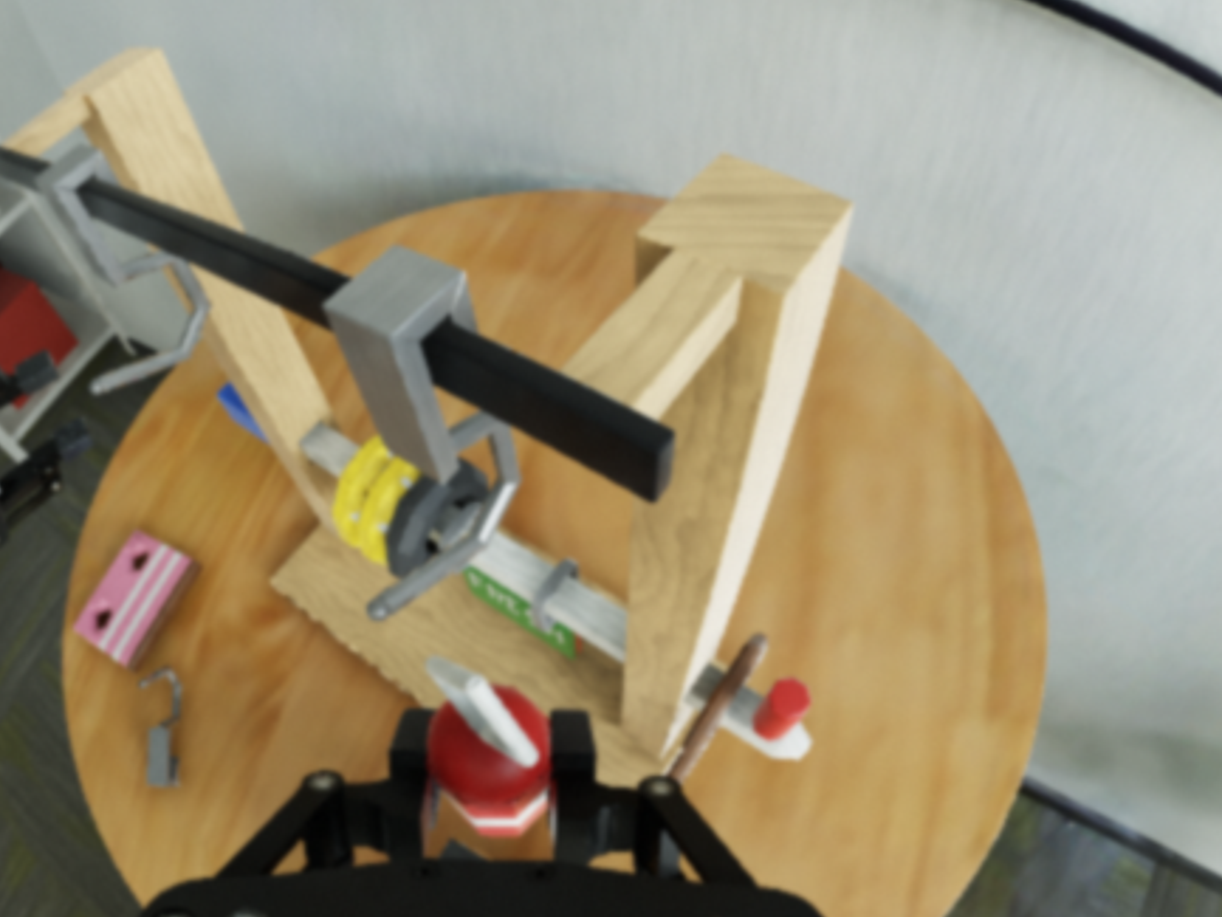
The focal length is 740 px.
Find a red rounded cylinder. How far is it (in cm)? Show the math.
Pixel: (467, 732)
Edge pixels: (426, 744), (550, 744)
Span in the image = 550 − 426 = 124 px
Physical span ≈ 2.1 cm
Distance from the camera = focal length × physical span / span in the image = 740 × 2.1 / 124 = 12.5 cm
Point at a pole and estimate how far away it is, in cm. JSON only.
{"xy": [574, 602], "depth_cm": 26.2}
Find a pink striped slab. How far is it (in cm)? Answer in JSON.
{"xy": [150, 599], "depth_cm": 38.8}
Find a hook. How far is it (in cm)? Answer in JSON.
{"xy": [404, 418], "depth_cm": 9.3}
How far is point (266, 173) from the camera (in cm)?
76.8
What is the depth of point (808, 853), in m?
0.299
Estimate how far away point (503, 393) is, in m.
0.081
